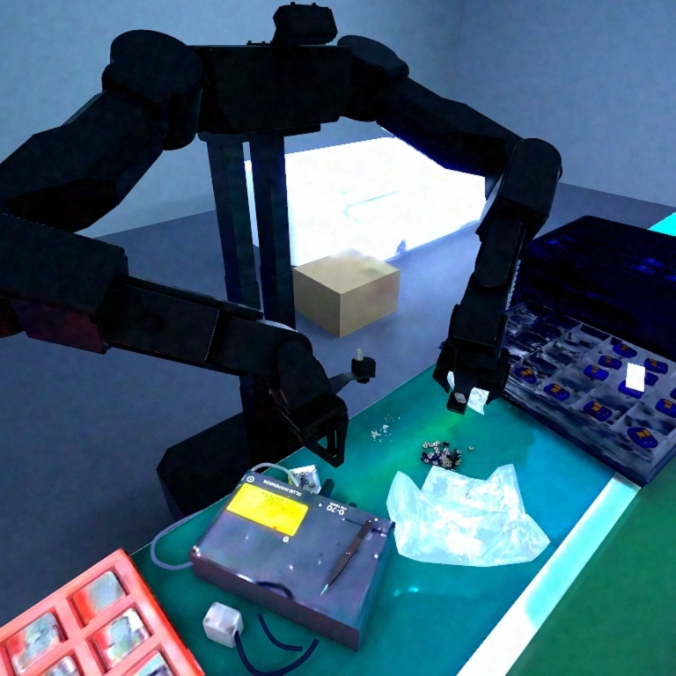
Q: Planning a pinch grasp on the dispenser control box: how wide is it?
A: 240 millimetres.
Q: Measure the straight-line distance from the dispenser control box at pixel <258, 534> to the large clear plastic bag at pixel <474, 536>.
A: 303 millimetres.
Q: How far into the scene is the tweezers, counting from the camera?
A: 568 millimetres.
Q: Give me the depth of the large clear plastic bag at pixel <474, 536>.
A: 635 millimetres.
